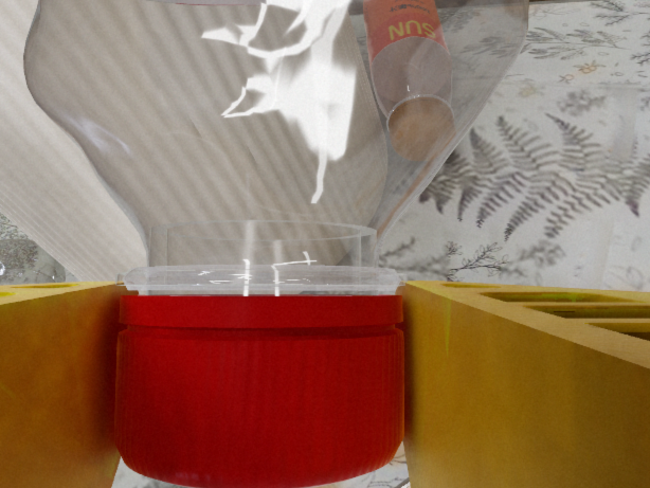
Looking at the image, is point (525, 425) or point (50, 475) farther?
point (50, 475)

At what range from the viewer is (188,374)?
0.064 metres

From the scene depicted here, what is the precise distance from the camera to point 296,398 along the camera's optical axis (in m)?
0.064

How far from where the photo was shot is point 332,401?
6.5 centimetres

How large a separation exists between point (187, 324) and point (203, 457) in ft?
0.042

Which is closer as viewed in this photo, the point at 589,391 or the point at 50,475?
the point at 589,391

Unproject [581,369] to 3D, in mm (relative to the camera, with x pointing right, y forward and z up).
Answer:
(12, 30, -6)

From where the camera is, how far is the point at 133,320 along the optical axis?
0.227 ft

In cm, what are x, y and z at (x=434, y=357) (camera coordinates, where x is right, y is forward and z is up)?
(1.0, 6.1, -1.0)

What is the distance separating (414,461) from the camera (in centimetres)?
7.4

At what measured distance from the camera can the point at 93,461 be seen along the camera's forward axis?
7.0 cm

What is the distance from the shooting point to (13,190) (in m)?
0.284

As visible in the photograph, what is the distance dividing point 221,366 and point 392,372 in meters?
0.020

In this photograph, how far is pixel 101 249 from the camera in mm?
315

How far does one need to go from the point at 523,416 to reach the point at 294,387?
0.097 feet

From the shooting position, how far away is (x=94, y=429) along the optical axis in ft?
0.230

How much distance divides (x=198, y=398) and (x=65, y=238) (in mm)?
276

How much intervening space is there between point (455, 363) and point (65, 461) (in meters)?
0.038

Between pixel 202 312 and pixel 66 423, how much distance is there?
0.054 feet

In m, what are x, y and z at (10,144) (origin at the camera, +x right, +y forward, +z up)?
(-0.129, 0.255, 0.041)
